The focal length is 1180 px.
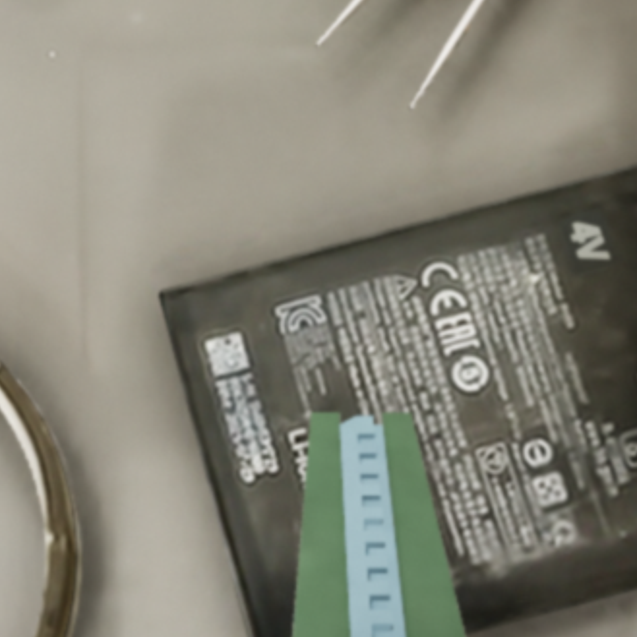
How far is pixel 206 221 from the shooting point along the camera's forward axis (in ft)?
0.64

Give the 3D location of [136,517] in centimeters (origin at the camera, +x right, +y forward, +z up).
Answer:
(-2.9, 18.4, -3.1)

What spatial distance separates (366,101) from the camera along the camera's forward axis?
20.1 centimetres

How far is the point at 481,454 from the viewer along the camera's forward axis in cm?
18.0

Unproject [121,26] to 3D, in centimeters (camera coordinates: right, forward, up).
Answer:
(-3.4, 20.5, 5.0)

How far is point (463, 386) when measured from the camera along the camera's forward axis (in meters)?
0.18

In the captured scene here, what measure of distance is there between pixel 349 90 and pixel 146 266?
46mm

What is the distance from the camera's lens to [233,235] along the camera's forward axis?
0.20 meters

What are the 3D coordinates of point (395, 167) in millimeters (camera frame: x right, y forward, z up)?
(13, 198, 25)

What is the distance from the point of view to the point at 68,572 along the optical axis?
169 millimetres

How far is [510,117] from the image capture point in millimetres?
201

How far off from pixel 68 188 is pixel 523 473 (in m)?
0.09

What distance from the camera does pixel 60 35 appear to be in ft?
0.67

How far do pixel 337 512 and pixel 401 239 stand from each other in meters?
0.07

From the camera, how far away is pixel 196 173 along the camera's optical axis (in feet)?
0.65

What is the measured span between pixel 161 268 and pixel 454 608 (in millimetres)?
99

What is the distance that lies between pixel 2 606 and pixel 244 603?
0.04 meters
